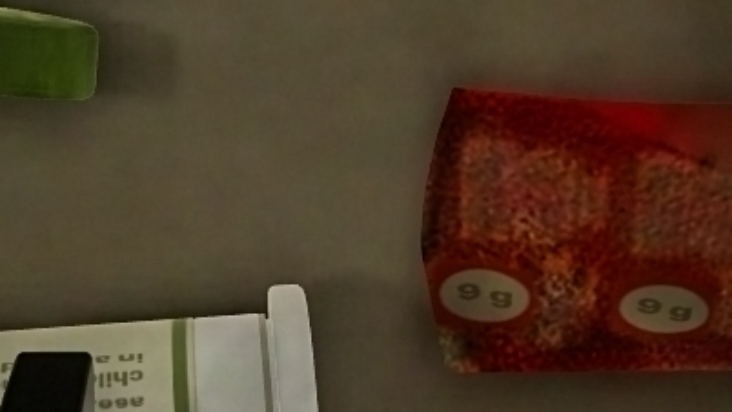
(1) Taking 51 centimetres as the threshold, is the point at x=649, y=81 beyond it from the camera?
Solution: no
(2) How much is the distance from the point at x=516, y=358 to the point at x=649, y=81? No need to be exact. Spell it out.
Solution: four centimetres
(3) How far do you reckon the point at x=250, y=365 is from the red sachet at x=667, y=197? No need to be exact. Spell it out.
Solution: six centimetres
